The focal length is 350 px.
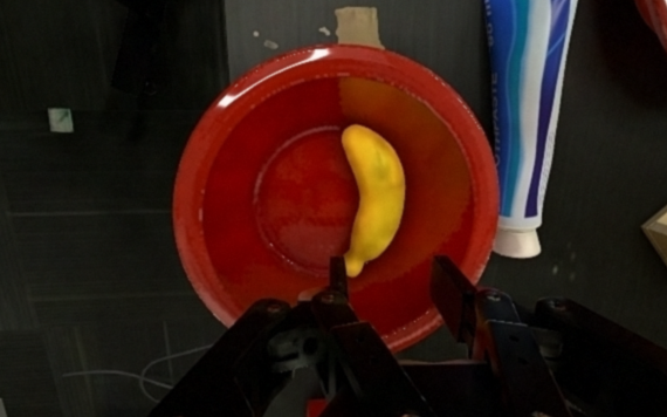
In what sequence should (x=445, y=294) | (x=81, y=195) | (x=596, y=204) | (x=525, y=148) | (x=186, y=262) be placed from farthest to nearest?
(x=81, y=195), (x=596, y=204), (x=525, y=148), (x=186, y=262), (x=445, y=294)

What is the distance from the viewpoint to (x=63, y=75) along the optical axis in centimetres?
82.2

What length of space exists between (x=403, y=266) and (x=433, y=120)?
0.097 metres

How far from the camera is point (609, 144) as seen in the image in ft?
0.822

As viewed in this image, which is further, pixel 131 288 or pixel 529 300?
pixel 131 288

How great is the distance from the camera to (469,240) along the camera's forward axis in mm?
201

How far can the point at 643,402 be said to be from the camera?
0.325 feet

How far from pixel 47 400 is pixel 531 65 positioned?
4.745ft

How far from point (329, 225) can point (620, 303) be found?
0.807ft

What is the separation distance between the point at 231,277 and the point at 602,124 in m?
0.262

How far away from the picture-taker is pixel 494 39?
0.678 ft

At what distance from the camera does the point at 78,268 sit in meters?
0.946

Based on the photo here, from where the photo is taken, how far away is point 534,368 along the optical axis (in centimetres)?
8.3

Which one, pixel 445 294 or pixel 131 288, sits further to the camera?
pixel 131 288

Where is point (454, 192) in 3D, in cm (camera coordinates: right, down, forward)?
(7.0, -0.9, 20.6)

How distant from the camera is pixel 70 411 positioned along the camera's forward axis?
1.057 meters

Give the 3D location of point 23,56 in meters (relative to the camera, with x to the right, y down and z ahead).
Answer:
(-0.720, -0.352, 0.801)
